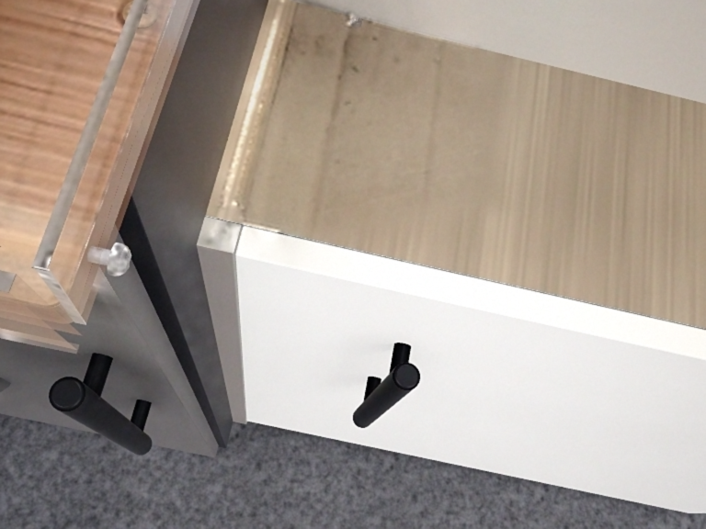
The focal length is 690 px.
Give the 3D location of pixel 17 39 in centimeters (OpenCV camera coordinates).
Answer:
(-6.6, -4.5, 13.7)

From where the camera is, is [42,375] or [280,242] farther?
[42,375]

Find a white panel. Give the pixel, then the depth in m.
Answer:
[489,356], 0.313 m

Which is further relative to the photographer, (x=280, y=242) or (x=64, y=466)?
(x=64, y=466)

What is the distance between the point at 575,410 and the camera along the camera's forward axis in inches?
14.86

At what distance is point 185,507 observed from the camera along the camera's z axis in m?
0.666

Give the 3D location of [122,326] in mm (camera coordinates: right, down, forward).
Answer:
(-72, 19, 216)

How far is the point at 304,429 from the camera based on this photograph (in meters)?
0.650

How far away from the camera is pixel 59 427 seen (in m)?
0.676

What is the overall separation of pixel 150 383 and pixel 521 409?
21.0 centimetres

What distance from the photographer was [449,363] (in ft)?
1.102

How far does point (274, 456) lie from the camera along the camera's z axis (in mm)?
693

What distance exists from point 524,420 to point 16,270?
1.181ft

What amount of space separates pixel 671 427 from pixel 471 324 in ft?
0.561

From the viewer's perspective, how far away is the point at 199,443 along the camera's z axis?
0.544 m

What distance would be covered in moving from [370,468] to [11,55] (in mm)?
624

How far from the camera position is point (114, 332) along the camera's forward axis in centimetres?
22.7

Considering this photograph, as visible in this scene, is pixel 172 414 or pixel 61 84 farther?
pixel 172 414
